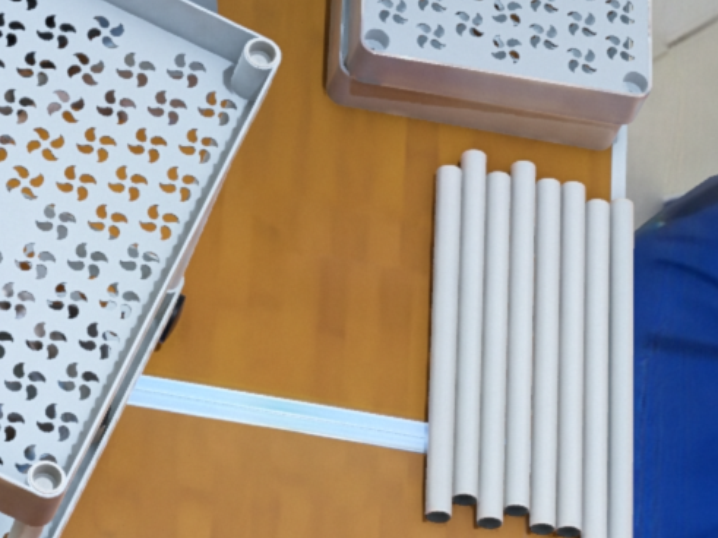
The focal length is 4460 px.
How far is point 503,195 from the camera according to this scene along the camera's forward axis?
2830mm

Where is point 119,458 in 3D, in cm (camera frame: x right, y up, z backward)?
(-14.4, -11.4, -268.5)

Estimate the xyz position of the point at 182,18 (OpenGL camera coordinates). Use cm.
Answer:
(-9.8, 13.9, -247.2)

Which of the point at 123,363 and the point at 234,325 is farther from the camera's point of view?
the point at 234,325

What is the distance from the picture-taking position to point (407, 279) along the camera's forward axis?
9.184 feet

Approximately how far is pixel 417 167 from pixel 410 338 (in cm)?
12.6

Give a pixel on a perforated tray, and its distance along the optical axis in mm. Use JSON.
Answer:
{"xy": [573, 94], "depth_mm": 2827}

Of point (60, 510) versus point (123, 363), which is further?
point (60, 510)

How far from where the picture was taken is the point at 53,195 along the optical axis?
7.922ft

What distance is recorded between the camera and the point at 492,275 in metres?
2.798

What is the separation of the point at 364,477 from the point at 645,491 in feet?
1.882

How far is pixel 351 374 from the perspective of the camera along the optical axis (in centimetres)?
275.4

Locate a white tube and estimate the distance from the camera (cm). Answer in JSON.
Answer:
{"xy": [516, 502], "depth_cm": 271.8}

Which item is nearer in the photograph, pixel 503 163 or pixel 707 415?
pixel 503 163

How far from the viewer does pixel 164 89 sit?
246.7 cm

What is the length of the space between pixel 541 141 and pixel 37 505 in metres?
0.682

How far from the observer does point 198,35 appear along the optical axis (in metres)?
2.479

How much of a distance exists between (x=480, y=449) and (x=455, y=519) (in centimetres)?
4.8

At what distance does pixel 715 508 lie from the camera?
10.702 feet
